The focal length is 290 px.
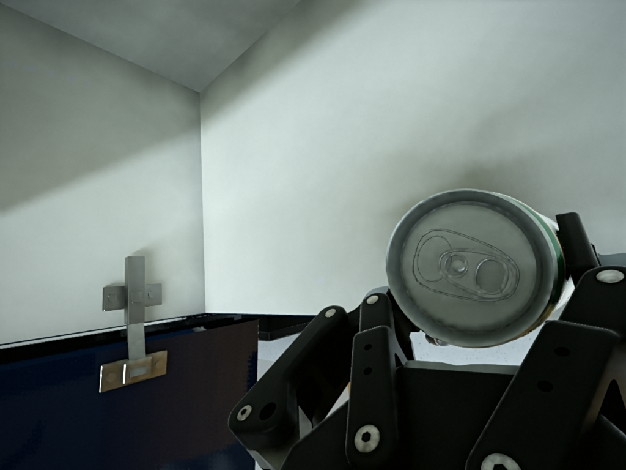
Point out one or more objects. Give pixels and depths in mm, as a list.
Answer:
- green can (480,273): 93 mm

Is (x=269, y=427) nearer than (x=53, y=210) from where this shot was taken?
Yes

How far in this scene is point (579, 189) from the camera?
0.155 m

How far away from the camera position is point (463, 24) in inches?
7.80

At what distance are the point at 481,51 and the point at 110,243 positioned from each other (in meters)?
0.376

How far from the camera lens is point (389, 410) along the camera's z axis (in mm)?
66

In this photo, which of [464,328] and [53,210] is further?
[53,210]

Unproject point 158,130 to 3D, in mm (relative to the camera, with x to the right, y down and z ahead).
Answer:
(-200, -135, 379)

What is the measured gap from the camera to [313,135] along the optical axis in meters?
0.282

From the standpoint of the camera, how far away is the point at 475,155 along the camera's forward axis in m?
0.189

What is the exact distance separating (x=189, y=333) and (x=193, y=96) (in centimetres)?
32.7

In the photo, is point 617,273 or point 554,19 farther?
point 554,19

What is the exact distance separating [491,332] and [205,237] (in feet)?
1.214

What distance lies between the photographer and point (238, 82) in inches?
14.57

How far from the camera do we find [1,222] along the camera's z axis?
259 millimetres

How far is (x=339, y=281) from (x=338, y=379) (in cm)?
13.3

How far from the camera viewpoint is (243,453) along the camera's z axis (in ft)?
1.326

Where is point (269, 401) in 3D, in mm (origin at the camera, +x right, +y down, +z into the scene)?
(-14, 53, 94)
